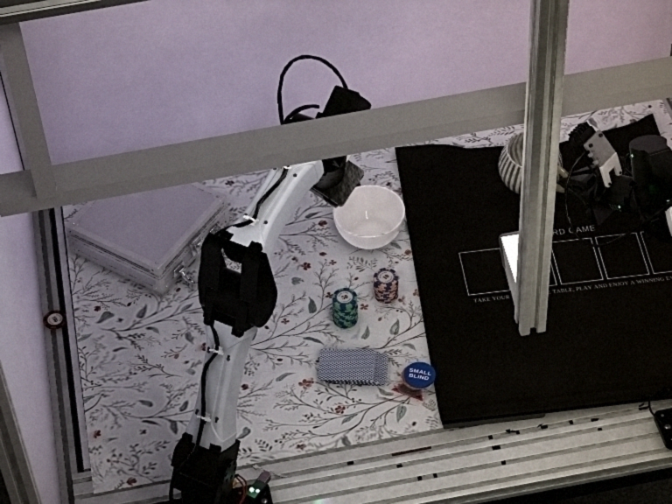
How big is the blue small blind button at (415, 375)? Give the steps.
Actual span ≈ 5.0 cm
Endpoints: (403, 375), (435, 375)
Span in pixels = 435 − 403 = 32 px
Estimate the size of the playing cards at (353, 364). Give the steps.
Actual span ≈ 8.8 cm
Endpoints: (319, 363), (374, 365)
Span in pixels = √((374 − 319)² + (365 − 363)²) = 55 px
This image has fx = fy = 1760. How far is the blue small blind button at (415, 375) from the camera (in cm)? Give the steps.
Depth = focal length × actual span ÷ span in pixels = 1760 × 5.0 ÷ 32 = 275.0 cm
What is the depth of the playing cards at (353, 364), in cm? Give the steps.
Depth = focal length × actual span ÷ span in pixels = 1760 × 8.8 ÷ 55 = 281.6 cm
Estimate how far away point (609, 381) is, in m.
2.77
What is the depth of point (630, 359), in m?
2.80
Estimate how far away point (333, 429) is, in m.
2.73
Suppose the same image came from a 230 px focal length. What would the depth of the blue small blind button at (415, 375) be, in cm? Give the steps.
Depth = focal length × actual span ÷ span in pixels = 230 × 5.0 ÷ 32 = 35.9 cm
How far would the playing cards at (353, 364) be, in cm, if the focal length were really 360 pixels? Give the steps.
Depth = focal length × actual span ÷ span in pixels = 360 × 8.8 ÷ 55 = 57.6 cm
